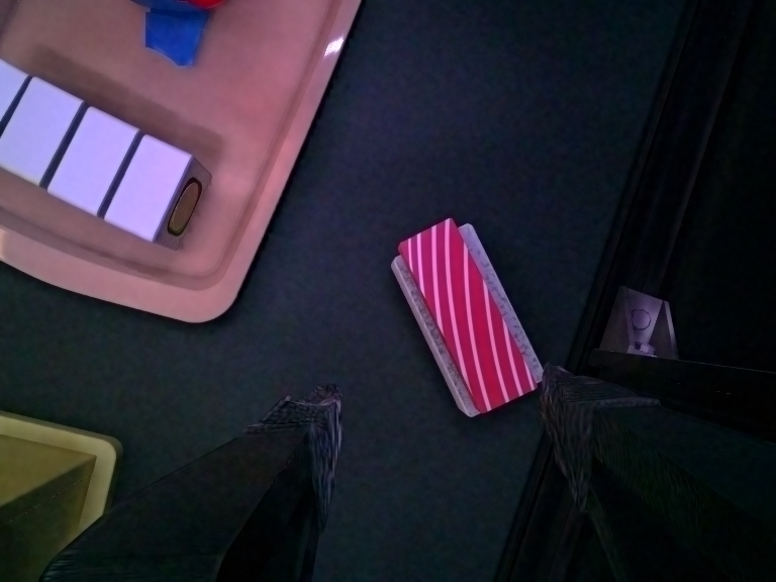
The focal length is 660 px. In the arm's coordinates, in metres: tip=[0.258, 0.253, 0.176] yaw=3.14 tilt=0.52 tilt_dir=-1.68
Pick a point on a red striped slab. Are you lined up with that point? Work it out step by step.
Red striped slab: at (487, 362)
Going straight down, the gripper lands at: (396, 355)
Error right in the picture ≈ 0.033 m
Error up in the picture ≈ -0.003 m
Picture right, in the arm's axes = (cos(yaw), sin(yaw)) = (cos(3.14), sin(3.14)) = (-1.000, 0.002)
Picture up, in the arm's axes = (-sin(yaw), cos(yaw)) = (-0.002, -1.000)
Move = error right * picture right + error up * picture up = 0.033 * (-1.000, 0.002) + (-0.003) * (-0.002, -1.000) = (-0.033, 0.003) m
New position = tip + move = (0.258, 0.253) + (-0.033, 0.003) = (0.225, 0.256) m
Length of the move = sqrt((-0.033)^2 + 0.003^2) = 0.033 m
Lined up (within 0.02 m)? 0.033 >= 0.02, so no
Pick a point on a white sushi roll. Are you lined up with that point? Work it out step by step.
White sushi roll: at (166, 197)
Going straight down, the gripper lands at: (396, 355)
Error right in the picture ≈ -0.087 m
Error up in the picture ≈ 0.066 m
Picture right, in the arm's axes = (cos(yaw), sin(yaw)) = (cos(3.14), sin(3.14)) = (-1.000, 0.002)
Picture up, in the arm's axes = (-sin(yaw), cos(yaw)) = (-0.002, -1.000)
Move = error right * picture right + error up * picture up = -0.087 * (-1.000, 0.002) + 0.066 * (-0.002, -1.000) = (0.087, -0.066) m
New position = tip + move = (0.258, 0.253) + (0.087, -0.066) = (0.345, 0.187) m
Length of the move = sqrt(0.087^2 + (-0.066)^2) = 0.109 m
Lined up (within 0.02 m)? 0.109 >= 0.02, so no
